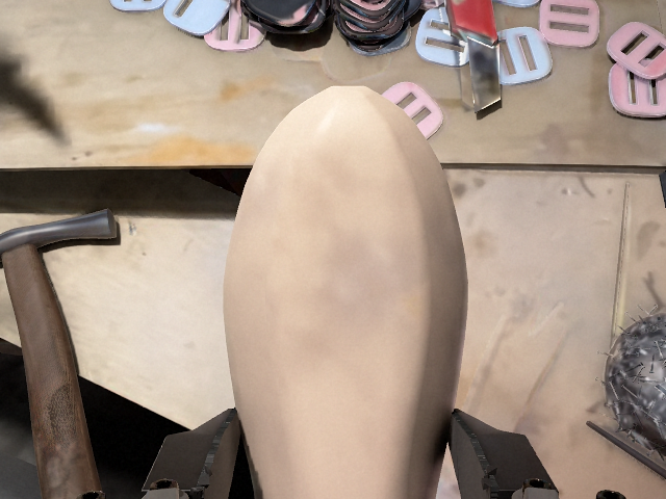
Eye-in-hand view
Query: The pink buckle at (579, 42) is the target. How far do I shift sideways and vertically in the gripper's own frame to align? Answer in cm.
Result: It's 16.4 cm to the right and 13.5 cm up.
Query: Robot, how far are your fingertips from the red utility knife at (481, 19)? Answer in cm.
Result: The gap is 35.9 cm.
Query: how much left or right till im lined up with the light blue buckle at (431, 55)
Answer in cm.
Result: 6.3 cm to the right.
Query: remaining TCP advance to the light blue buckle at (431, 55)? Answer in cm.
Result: 31.7 cm ahead.
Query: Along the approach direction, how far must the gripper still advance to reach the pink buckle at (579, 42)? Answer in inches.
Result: Roughly 12.7 in ahead of the tips.
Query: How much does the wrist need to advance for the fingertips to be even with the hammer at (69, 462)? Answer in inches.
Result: The hammer at (69, 462): 9.7 in.
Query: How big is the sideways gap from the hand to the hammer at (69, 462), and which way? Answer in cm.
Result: That's 17.3 cm to the left.
